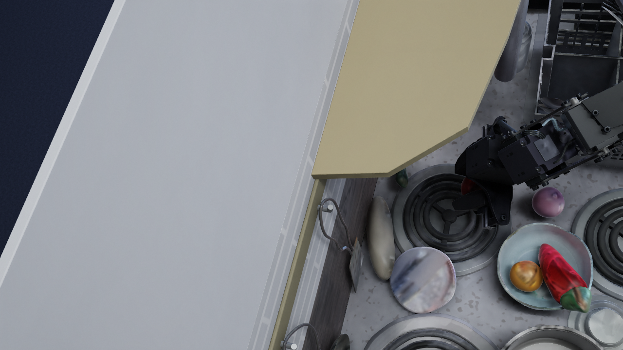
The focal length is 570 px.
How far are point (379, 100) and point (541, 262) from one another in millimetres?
259

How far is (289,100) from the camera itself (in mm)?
374

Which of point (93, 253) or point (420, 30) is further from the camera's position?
point (420, 30)

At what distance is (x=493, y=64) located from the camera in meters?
0.438

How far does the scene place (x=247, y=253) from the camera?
1.137ft

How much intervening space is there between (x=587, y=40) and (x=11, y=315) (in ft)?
2.106

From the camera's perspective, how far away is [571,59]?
561 mm

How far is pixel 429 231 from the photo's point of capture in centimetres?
63.0

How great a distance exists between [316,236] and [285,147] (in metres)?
0.123

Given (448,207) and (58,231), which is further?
(448,207)

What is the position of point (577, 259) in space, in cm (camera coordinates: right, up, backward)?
(27.1, -8.6, -58.0)

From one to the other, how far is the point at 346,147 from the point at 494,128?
13.3 centimetres

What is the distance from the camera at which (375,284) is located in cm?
63.5

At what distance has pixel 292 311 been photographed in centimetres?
45.1

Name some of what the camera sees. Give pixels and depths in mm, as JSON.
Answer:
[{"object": "golden-yellow round toy food", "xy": [527, 274], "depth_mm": 568}, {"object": "pale toy radish", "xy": [383, 219], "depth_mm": 632}, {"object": "slotted spatula", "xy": [356, 271], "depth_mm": 617}, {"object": "round whitish disc", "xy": [429, 275], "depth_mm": 608}, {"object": "red toy pepper", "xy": [579, 296], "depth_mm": 525}, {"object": "purple toy onion", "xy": [552, 201], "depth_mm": 588}]

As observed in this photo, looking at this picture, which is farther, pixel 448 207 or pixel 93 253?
pixel 448 207

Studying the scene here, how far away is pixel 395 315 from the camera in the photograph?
24.32 inches

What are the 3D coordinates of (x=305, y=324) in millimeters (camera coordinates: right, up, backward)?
(-5, -121, -460)
